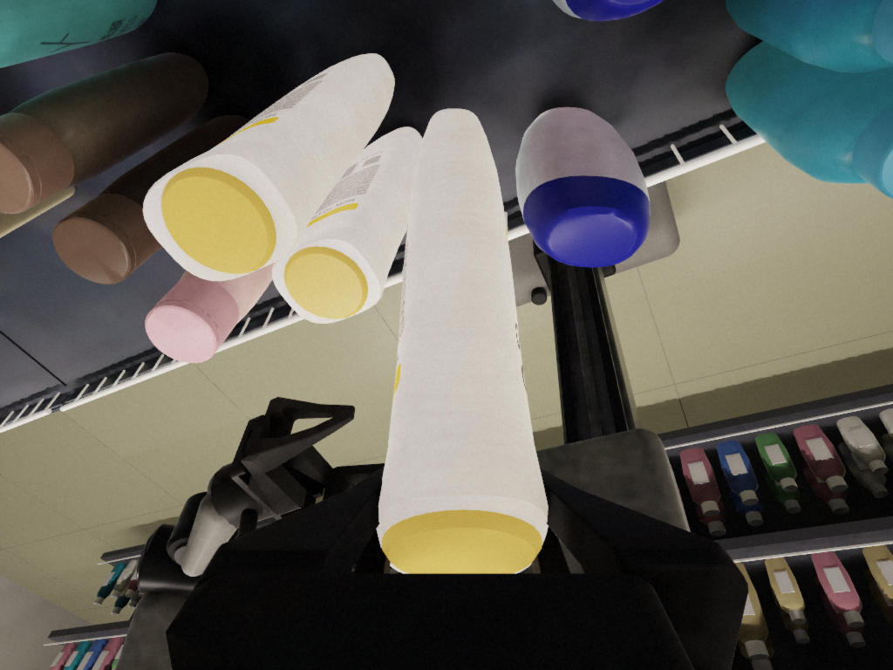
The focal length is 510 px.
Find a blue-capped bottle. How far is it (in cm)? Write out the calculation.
Position in the image: (602, 154)
Edge pixels: (516, 165), (632, 150)
Size in the image = sqrt((632 - 516)^2 + (165 - 150)^2) = 117 px
Real size ≈ 6.4 cm
Distance from the camera = focal length * real size / size in the image = 510 * 6.4 / 117 = 27.9 cm
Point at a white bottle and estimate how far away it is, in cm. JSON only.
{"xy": [449, 438], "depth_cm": 12.4}
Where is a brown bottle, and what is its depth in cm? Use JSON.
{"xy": [98, 121], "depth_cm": 26.3}
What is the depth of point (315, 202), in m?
0.202
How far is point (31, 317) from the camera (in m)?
0.535
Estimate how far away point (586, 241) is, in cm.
23.3
